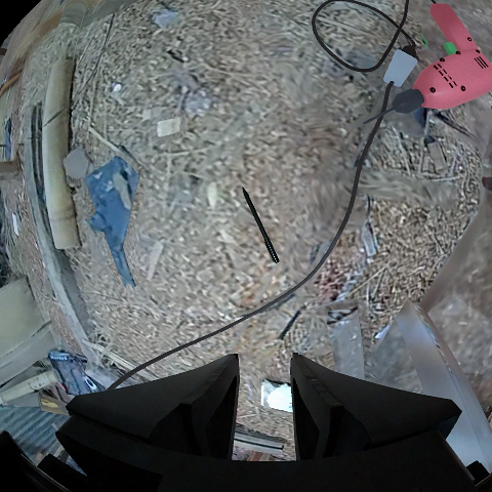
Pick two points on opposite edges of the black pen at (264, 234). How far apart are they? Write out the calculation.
Physical size ≈ 13.5 cm
Edge pixels: (242, 186), (277, 263)
Apparent size = √((277 − 242)² + (263 − 186)²) = 85 px
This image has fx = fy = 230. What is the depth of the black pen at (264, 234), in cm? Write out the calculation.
Depth = focal length × physical size / apparent size = 230 × 13.5 / 85 = 36.5 cm
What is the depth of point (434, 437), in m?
0.021
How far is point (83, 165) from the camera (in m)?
0.416
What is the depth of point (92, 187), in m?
0.433
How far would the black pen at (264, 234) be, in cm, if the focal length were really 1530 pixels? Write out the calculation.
Depth = focal length × physical size / apparent size = 1530 × 13.5 / 85 = 243.0 cm
